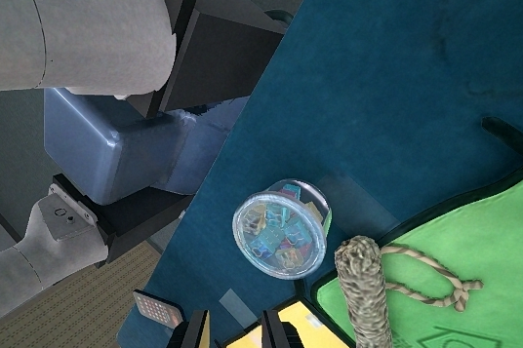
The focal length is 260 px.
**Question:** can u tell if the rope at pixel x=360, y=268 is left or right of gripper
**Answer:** right

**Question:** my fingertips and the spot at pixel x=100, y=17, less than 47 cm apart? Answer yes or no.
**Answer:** yes

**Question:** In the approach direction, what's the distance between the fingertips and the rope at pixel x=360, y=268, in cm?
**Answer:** approximately 14.5 cm

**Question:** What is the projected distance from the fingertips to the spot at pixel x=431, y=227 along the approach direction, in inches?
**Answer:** approximately 5.5 in

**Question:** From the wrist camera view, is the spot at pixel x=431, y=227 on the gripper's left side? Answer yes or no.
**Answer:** no

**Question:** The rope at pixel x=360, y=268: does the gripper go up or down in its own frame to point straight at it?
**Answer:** down

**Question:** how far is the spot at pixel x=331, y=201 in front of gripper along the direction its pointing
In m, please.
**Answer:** approximately 0.188 m

